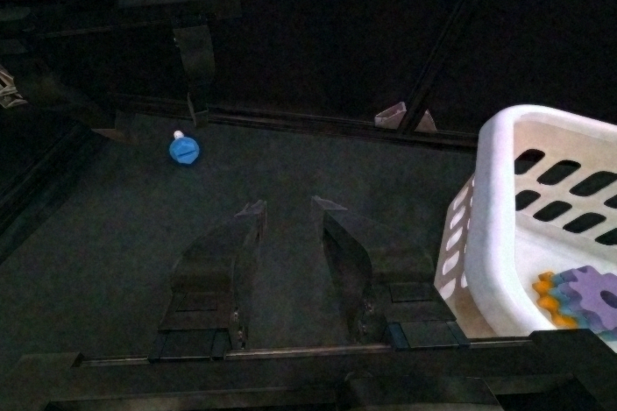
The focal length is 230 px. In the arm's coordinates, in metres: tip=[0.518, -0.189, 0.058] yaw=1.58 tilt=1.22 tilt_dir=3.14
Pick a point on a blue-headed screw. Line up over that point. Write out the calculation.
Blue-headed screw: at (187, 149)
Going straight down, the gripper lands at: (283, 259)
Gap right in the image ≈ -0.109 m
Gap up in the image ≈ 0.128 m
Image right, in the arm's axes = (cos(yaw), sin(yaw)) = (cos(1.58), sin(1.58)) = (-0.009, 1.000)
Image up, in the arm's axes = (-sin(yaw), cos(yaw)) = (-1.000, -0.009)
Move = gap right · image right + gap up · image up = -0.109 · (-0.009, 1.000) + 0.128 · (-1.000, -0.009) = (-0.127, -0.110) m
New position = tip + move = (0.518, -0.189) + (-0.127, -0.110) = (0.391, -0.299) m
Length of the move = √((-0.127)² + (-0.110)²) = 0.168 m
Lined up to begin with (within 0.02 m)? 0.168 ≥ 0.02, so no
